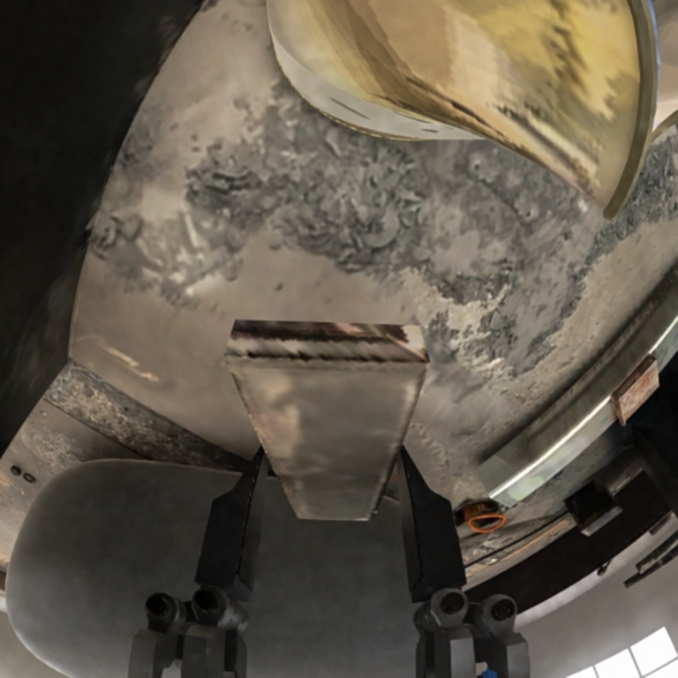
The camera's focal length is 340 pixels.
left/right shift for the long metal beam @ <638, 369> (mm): right by 335
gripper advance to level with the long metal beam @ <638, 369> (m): 0.126
